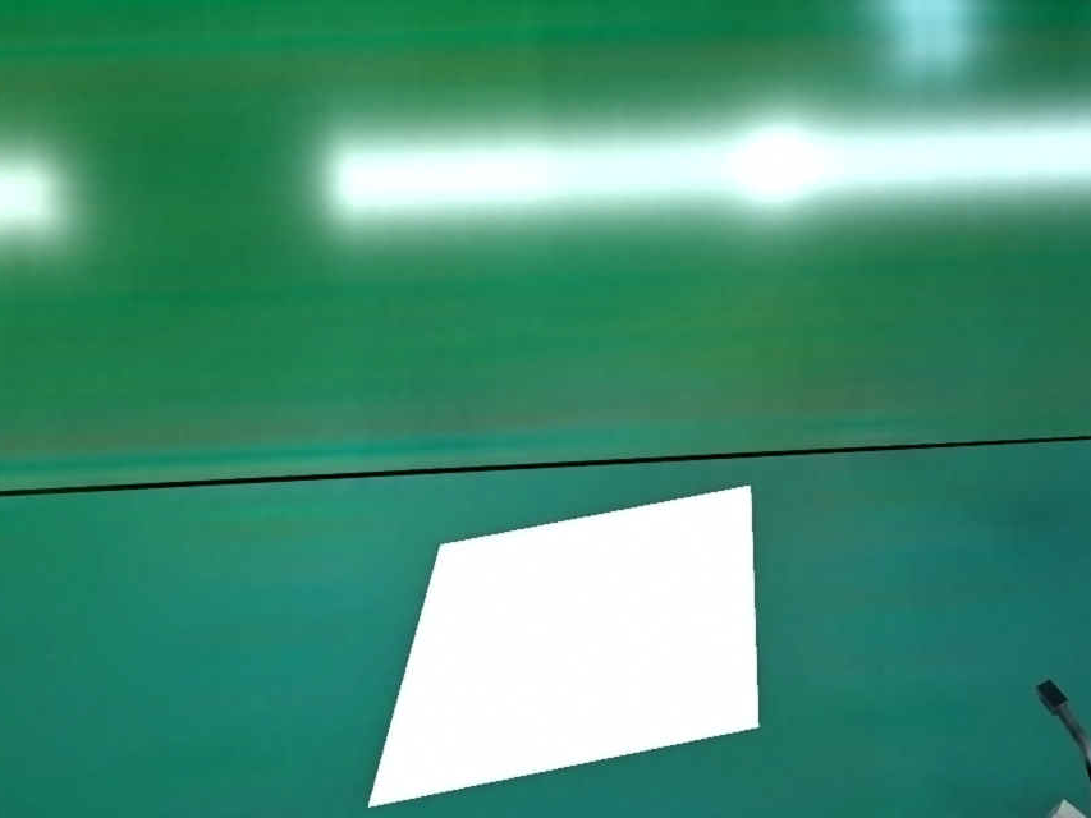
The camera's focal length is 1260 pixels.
Q: Is the width of the small white card above 1.5 centimetres? (Y/N)
A: Y
Q: How long is the small white card from one end to the other, in cm?
A: 4.8 centimetres
